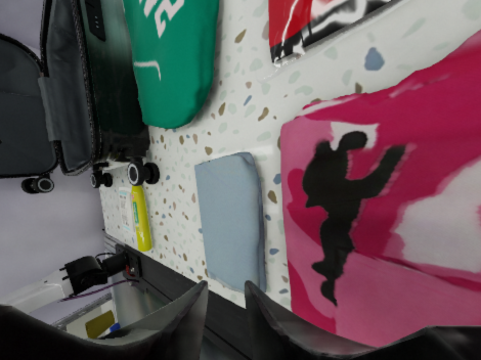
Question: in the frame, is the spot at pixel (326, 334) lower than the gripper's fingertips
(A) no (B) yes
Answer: (B)

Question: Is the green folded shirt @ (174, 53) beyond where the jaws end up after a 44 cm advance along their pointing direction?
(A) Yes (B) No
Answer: (B)

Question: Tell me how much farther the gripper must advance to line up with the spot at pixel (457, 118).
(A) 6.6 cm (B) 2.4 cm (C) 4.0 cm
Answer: (B)

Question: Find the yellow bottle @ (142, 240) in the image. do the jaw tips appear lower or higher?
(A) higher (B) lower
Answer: (B)

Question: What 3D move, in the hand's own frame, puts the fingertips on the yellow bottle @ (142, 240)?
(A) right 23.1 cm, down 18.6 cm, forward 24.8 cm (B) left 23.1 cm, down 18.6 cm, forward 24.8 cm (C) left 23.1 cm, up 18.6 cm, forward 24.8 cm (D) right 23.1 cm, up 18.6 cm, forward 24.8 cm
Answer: (B)

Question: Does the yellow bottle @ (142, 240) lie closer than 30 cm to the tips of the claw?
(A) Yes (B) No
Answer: (B)

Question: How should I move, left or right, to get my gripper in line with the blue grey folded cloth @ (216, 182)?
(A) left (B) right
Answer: (A)

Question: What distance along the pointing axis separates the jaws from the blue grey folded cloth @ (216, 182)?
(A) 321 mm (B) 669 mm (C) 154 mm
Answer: (C)

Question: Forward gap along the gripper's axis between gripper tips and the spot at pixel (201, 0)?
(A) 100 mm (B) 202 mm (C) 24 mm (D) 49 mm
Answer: (B)

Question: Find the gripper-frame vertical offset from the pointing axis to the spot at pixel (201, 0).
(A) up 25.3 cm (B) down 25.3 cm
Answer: (A)

